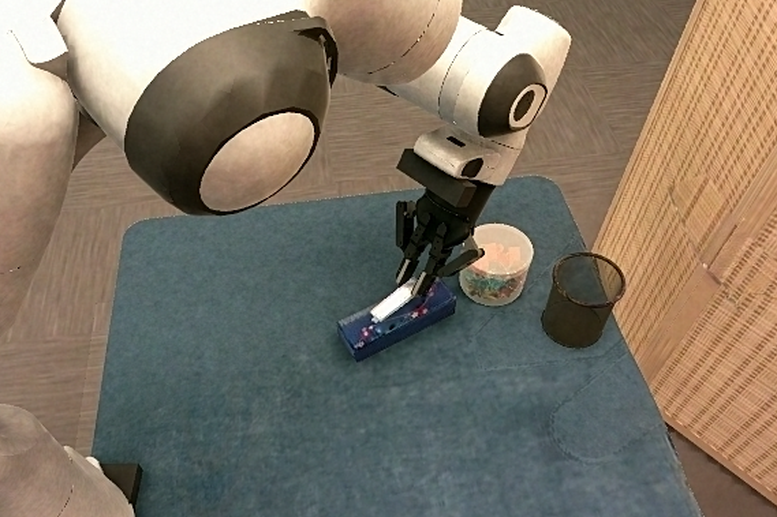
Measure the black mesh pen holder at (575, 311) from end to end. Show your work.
Real size ≈ 13.0 cm
Endpoints: (557, 343), (601, 255)
Size in the image = √((601 - 557)² + (343 - 255)²) = 98 px
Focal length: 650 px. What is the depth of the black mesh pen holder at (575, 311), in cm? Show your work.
Distance from the camera = focal length × real size / size in the image = 650 × 13.0 / 98 = 86.2 cm
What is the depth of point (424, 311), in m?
0.876
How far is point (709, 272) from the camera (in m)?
1.233
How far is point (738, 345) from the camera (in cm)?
128.8
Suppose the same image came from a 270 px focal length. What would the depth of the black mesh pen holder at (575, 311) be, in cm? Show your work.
Distance from the camera = focal length × real size / size in the image = 270 × 13.0 / 98 = 35.8 cm
